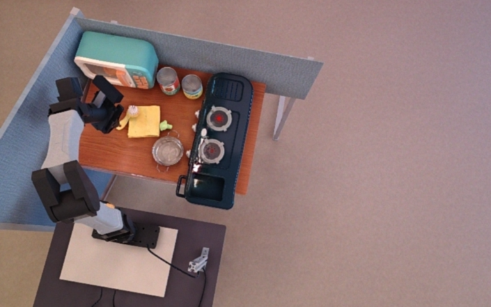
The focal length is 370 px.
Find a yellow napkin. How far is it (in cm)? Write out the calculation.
Pixel: (148, 125)
Edge pixels: (129, 121), (159, 121)
Size in the image = 159 - 129 = 30 px
True size ≈ 10.1 cm
Distance from the camera = focal length * true size / size in the image = 370 * 10.1 / 30 = 124.6 cm
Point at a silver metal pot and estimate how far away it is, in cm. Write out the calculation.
Pixel: (169, 145)
Edge pixels: (153, 157), (183, 148)
Size in the image = sqrt((183 - 153)^2 + (157 - 148)^2) = 31 px
True size ≈ 9.9 cm
Distance from the camera = focal length * true size / size in the image = 370 * 9.9 / 31 = 118.2 cm
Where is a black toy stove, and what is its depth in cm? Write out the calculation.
Pixel: (207, 174)
Edge pixels: (203, 205), (227, 73)
Size in the image = sqrt((227 - 203)^2 + (205 - 73)^2) = 134 px
True size ≈ 45.0 cm
Distance from the camera = focal length * true size / size in the image = 370 * 45.0 / 134 = 124.3 cm
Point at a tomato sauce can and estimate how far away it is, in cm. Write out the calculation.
Pixel: (167, 91)
Edge pixels: (161, 90), (179, 84)
Size in the image = sqrt((179 - 161)^2 + (90 - 84)^2) = 19 px
True size ≈ 6.4 cm
Distance from the camera = focal length * true size / size in the image = 370 * 6.4 / 19 = 124.6 cm
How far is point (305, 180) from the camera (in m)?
1.952
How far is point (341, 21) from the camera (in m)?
2.179
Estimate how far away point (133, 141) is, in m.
1.230
